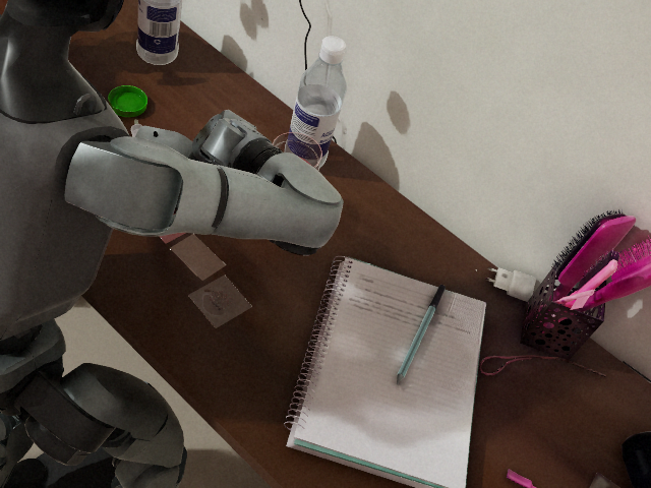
distance from camera to the teal pen seen at 406,362	38.1 inches.
depth reading for the white spiral notebook seen at 360,424	35.9 inches.
depth at the black brush holder seen at 556,341	40.7 inches.
the spot at 465,417 range from camera	37.3 inches.
